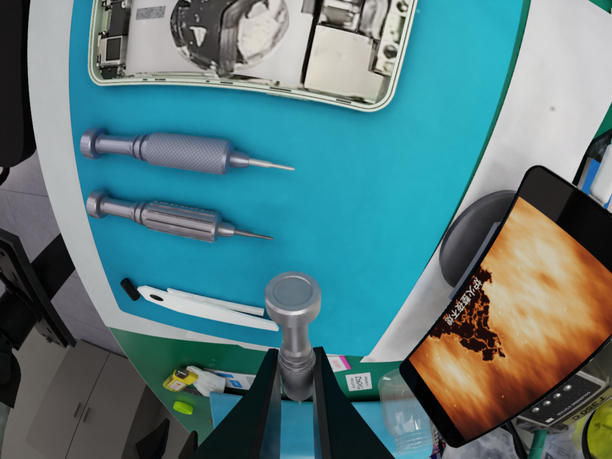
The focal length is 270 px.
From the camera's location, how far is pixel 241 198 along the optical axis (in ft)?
0.45

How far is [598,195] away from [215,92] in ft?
0.55

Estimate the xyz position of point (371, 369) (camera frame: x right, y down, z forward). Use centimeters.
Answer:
(6.4, 13.6, 23.6)

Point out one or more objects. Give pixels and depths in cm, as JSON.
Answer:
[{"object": "black smartphone", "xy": [489, 366], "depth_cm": 10.8}, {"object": "grey screwdriver", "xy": [283, 290], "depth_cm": 8.0}, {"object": "phone stand", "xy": [464, 237], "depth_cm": 13.8}, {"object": "purple-grey screwdriver", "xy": [194, 151], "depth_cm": 10.7}]

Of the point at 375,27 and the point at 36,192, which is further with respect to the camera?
the point at 36,192

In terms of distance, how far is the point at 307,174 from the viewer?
0.419 ft

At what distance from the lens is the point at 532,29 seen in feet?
0.25

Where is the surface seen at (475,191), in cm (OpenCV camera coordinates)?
(9.3, -2.1, 12.9)

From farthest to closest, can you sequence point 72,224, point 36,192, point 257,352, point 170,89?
point 36,192
point 257,352
point 72,224
point 170,89

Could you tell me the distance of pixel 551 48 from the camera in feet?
0.25

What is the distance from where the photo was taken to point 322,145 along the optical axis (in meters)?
0.12

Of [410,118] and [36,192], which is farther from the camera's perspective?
[36,192]

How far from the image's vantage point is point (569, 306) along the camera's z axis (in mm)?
72

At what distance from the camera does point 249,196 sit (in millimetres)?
135

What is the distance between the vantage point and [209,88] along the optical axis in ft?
0.34

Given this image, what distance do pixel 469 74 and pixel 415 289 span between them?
0.13m

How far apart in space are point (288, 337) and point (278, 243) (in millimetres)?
70

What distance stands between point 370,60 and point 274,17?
1.72 inches
